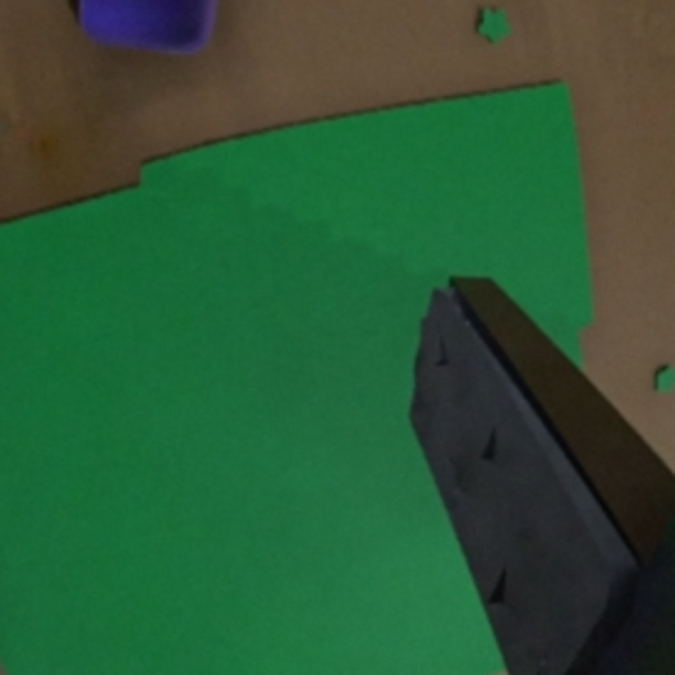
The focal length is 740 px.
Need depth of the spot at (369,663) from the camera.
Roughly 18.4 centimeters
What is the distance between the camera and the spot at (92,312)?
Roughly 14.2 centimeters
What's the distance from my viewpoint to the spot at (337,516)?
Roughly 16.7 centimeters
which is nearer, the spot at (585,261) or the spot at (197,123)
The spot at (197,123)
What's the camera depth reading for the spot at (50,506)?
Roughly 15.3 centimeters
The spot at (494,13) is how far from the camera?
Roughly 13.7 centimeters
